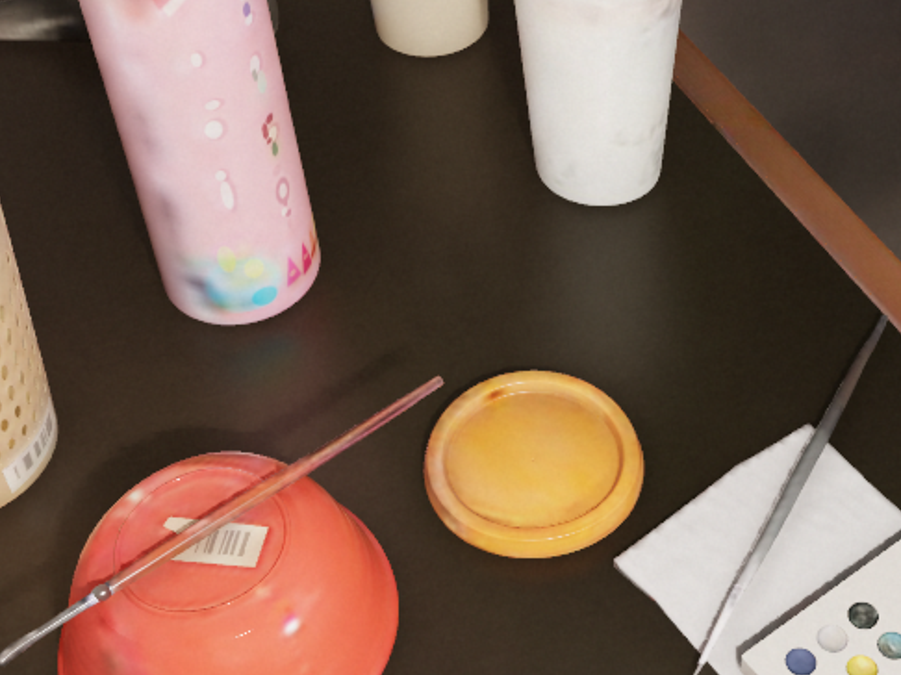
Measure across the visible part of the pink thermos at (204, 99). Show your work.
True size ≈ 6.1 cm
Endpoints: (115, 118), (283, 84)
Size in the image = √((283 - 115)² + (118 - 84)²) = 171 px
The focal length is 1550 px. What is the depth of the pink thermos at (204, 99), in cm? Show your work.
Distance from the camera = focal length · true size / size in the image = 1550 · 6.1 / 171 = 55.3 cm
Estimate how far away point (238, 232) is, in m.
0.593
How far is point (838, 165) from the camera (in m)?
1.422
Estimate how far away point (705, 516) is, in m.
0.555
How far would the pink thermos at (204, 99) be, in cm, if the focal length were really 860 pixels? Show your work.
Distance from the camera = focal length · true size / size in the image = 860 · 6.1 / 171 = 30.7 cm
